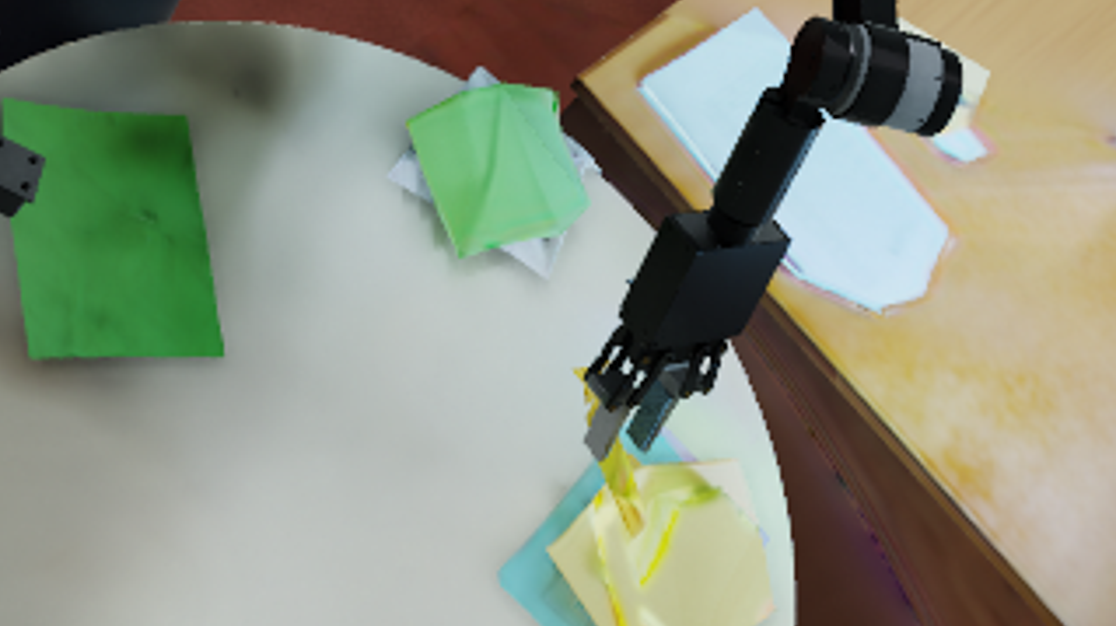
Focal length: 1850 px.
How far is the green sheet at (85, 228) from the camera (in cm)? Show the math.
Actual span ≈ 14.5 cm
Edge pixels: (14, 234), (202, 220)
Span in the image = √((202 − 14)² + (234 − 220)²) = 189 px
Distance = focal length × actual span ÷ span in the image = 1850 × 14.5 ÷ 189 = 141.9 cm
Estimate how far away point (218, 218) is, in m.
1.444
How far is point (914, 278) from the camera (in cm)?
181.2
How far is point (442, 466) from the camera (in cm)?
143.7
